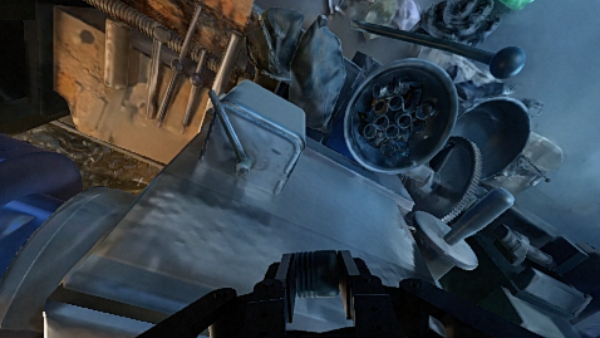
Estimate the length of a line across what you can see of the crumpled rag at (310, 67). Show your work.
True span ~ 13.4 cm
Opposite edges: (261, 70), (345, 66)
Span in the image = sqrt((345 - 261)**2 + (70 - 66)**2) = 84 px
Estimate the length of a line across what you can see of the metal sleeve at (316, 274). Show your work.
True span ~ 2.7 cm
Opposite edges: (315, 250), (318, 297)
Span in the image = sqrt((318 - 315)**2 + (297 - 250)**2) = 47 px
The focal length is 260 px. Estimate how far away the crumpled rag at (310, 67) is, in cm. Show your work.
Distance = focal length * true span / span in the image = 260 * 13.4 / 84 = 41.5 cm
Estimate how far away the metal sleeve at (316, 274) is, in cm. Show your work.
Distance = focal length * true span / span in the image = 260 * 2.7 / 47 = 14.9 cm
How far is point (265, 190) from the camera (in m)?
0.319
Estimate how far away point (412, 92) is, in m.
0.466
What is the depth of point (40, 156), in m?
0.254
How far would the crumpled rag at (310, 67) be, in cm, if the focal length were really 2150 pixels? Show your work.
Distance = focal length * true span / span in the image = 2150 * 13.4 / 84 = 343.0 cm
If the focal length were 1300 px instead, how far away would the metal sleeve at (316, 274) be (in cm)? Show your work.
Distance = focal length * true span / span in the image = 1300 * 2.7 / 47 = 74.7 cm
